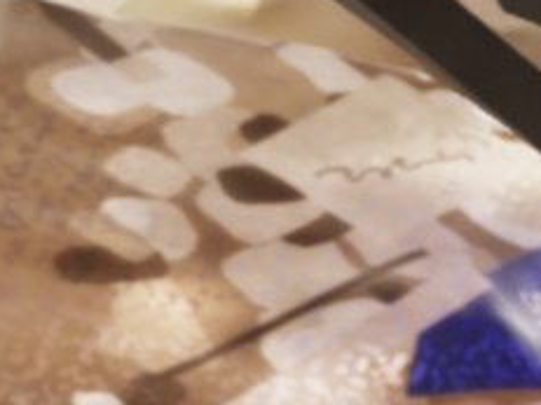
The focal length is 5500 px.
| the point at (504, 118) to the point at (392, 1) dist (centimeters) | 3.2 |
| d(the point at (525, 99), the point at (509, 108)) (centimeters) | 0.3 |
| the point at (403, 24) distance from lens (centimeters) | 85.2 |
